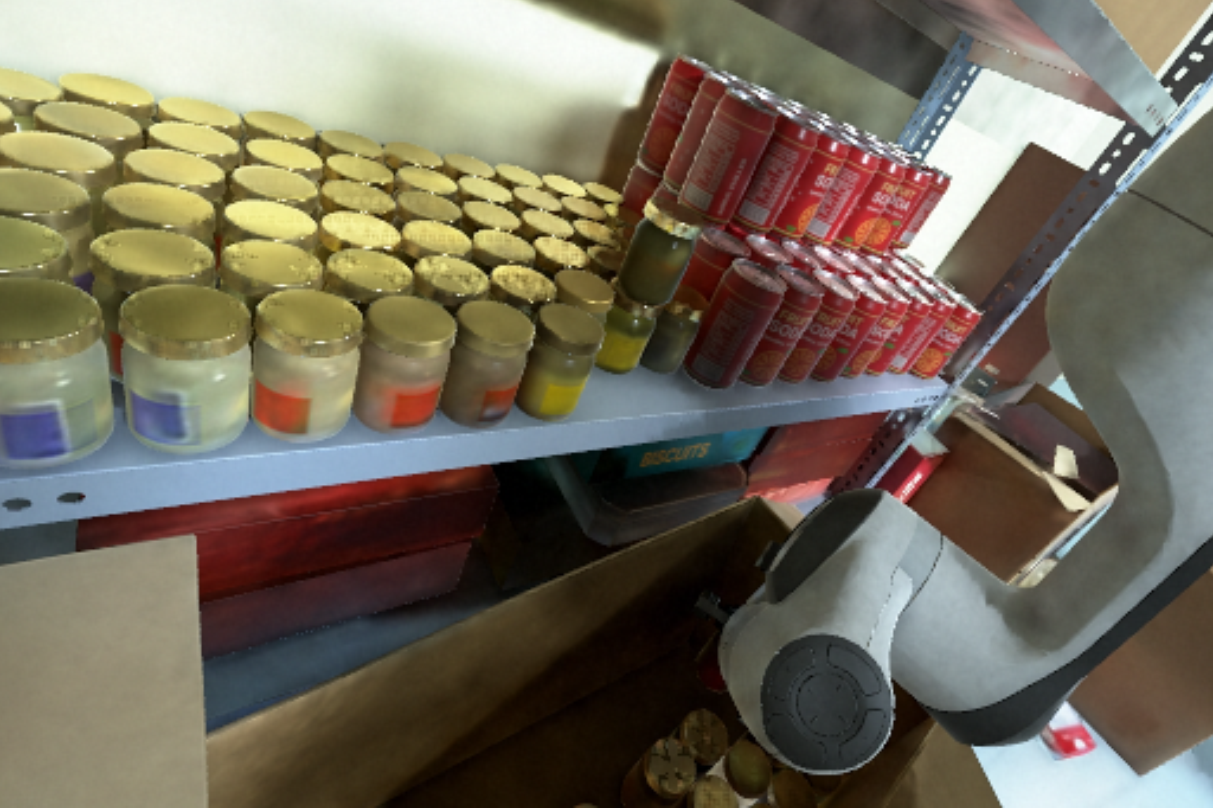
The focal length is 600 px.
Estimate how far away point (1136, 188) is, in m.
0.28
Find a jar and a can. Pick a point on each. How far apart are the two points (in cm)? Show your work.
Jar: pixel (43, 411), depth ≈ 26.2 cm
Can: pixel (723, 157), depth ≈ 55.6 cm
Gap across the image ≈ 39.1 cm
Depth gap = 55.6 - 26.2 = 29.4 cm
Distance = sqrt(gap across the image^2 + depth gap^2) = sqrt(39.1^2 + 29.4^2) = 48.9 cm
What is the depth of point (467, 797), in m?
0.55
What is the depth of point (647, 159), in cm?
66.5
